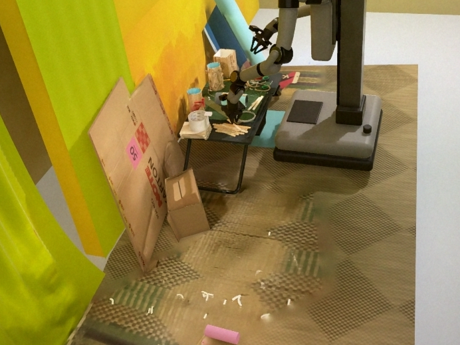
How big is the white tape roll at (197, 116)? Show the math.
Real span ≈ 9.5 cm
Edge pixels: (188, 120), (208, 120)
Apparent span = 208 − 188 = 20 px
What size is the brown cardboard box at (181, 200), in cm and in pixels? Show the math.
Real span ≈ 29.1 cm
Edge pixels: (174, 175), (191, 235)
Apparent span = √((191 − 174)² + (235 − 175)²) = 62 px
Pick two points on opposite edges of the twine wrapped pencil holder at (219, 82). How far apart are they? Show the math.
Real span ≈ 15.0 cm
Edge pixels: (212, 62), (216, 90)
Apparent span = √((216 − 212)² + (90 − 62)²) = 28 px
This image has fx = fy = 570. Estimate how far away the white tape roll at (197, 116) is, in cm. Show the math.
Depth = focal length × real span / apparent span = 570 × 9.5 / 20 = 270.8 cm
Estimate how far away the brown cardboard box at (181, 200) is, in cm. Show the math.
Depth = focal length × real span / apparent span = 570 × 29.1 / 62 = 267.5 cm
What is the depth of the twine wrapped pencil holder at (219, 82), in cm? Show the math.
Depth = focal length × real span / apparent span = 570 × 15.0 / 28 = 305.4 cm
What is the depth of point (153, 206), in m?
2.566
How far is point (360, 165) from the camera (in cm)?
271.0
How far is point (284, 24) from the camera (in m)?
2.356
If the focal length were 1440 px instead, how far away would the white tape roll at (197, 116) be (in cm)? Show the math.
Depth = focal length × real span / apparent span = 1440 × 9.5 / 20 = 684.0 cm
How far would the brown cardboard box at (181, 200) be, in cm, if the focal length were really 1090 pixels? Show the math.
Depth = focal length × real span / apparent span = 1090 × 29.1 / 62 = 511.6 cm
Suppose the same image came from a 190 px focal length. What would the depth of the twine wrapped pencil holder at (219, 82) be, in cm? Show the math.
Depth = focal length × real span / apparent span = 190 × 15.0 / 28 = 101.8 cm
